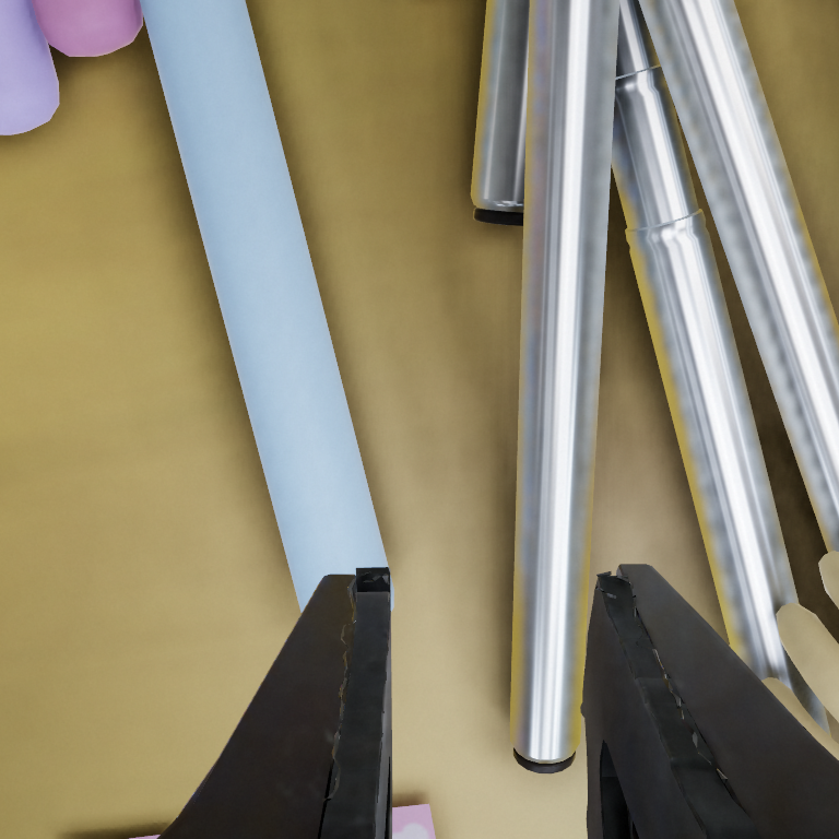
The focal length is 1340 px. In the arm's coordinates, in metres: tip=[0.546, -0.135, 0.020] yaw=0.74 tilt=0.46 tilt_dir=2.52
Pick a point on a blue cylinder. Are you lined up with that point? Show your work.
Blue cylinder: at (213, 39)
Where the gripper would land: (514, 441)
Gap right in the picture ≈ -0.037 m
Gap up in the picture ≈ 0.051 m
Picture right, in the arm's axes = (cos(yaw), sin(yaw)) = (cos(0.74), sin(0.74)) = (0.738, 0.674)
Picture up, in the arm's axes = (-sin(yaw), cos(yaw)) = (-0.674, 0.738)
Move = gap right × picture right + gap up × picture up = -0.037 × (0.738, 0.674) + 0.051 × (-0.674, 0.738) = (-0.062, 0.013) m
Goal = tip + move = (0.546, -0.135) + (-0.062, 0.013) = (0.484, -0.122) m
Length of the move = √((-0.062)² + 0.013²) = 0.063 m
Lined up (within 0.02 m)? 0.063 ≥ 0.02, so no
